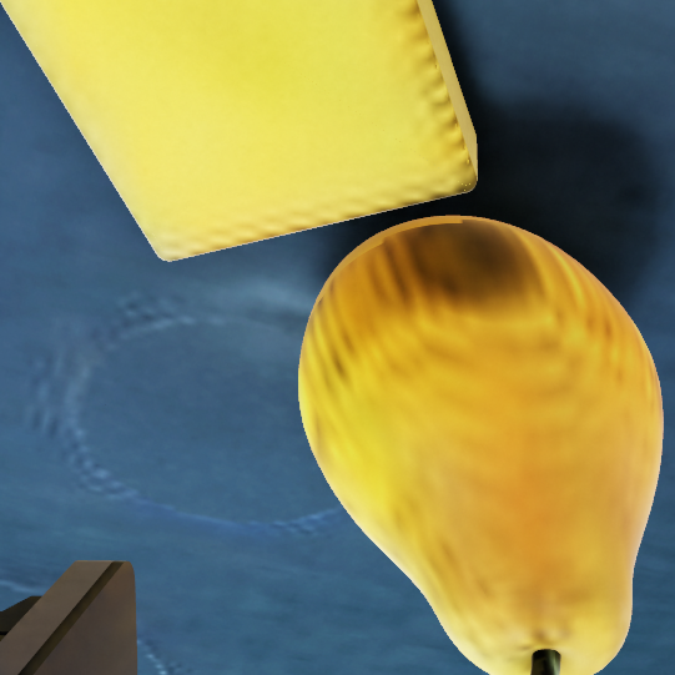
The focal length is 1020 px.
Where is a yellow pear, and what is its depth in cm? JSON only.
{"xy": [525, 414], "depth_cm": 18.2}
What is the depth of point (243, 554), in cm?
32.8
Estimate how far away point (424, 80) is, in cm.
19.0
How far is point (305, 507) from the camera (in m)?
0.312
